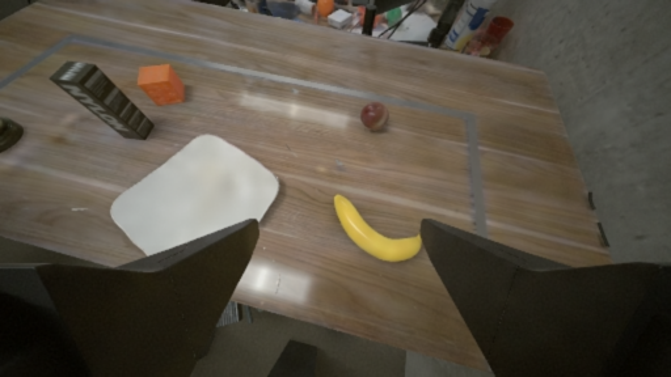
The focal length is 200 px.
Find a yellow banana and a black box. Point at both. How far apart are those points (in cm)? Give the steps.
Yellow banana: pixel (404, 245), depth ≈ 30.7 cm
Black box: pixel (106, 107), depth ≈ 32.4 cm
Gap in the image plane ≈ 52.1 cm
Depth gap = 32.4 - 30.7 = 1.7 cm
Straight-line distance = √(gap in the image plane² + depth gap²) = √(52.1² + 1.7²) = 52.1 cm
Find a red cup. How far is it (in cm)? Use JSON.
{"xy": [501, 32], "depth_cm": 72.7}
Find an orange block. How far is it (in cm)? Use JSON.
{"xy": [161, 76], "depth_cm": 40.3}
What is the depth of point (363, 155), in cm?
41.3
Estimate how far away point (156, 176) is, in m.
0.352
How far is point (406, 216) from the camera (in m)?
0.361
